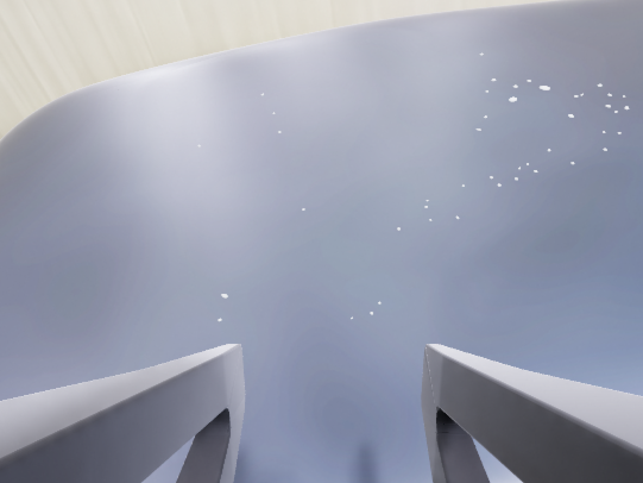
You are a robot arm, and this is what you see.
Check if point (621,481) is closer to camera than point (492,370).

yep

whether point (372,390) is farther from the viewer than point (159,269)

nope

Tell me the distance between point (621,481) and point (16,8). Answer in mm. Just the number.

501

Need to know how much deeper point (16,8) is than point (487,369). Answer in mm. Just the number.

348

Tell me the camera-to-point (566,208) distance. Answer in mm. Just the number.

226

